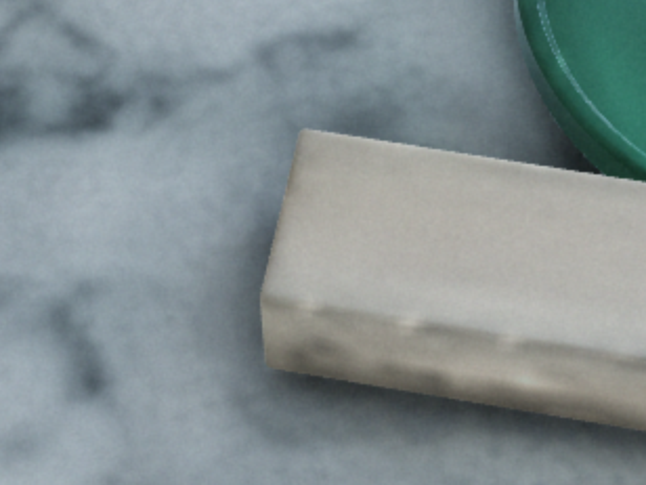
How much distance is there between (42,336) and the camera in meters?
0.315

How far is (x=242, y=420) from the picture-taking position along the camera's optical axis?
0.307 m

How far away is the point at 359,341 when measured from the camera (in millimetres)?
300

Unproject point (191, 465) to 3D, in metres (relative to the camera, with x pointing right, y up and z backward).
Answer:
(-0.015, -0.026, -0.304)

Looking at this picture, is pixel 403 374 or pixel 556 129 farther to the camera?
pixel 556 129

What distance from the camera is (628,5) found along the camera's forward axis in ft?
1.097

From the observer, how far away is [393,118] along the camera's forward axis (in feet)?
1.088

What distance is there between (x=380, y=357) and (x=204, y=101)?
0.050 meters

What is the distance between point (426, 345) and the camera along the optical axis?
0.298 metres

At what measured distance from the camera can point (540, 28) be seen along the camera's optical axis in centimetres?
33.1

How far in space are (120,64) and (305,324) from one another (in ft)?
0.183

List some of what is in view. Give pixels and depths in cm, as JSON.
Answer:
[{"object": "wooden block", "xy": [617, 311], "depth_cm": 29.5}]

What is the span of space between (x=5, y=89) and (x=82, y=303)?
3.5 cm

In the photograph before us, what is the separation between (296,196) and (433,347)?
0.025m

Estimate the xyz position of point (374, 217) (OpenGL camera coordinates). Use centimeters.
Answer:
(0.6, 0.3, -30.3)

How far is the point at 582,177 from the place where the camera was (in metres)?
0.306

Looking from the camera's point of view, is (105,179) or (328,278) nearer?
(328,278)
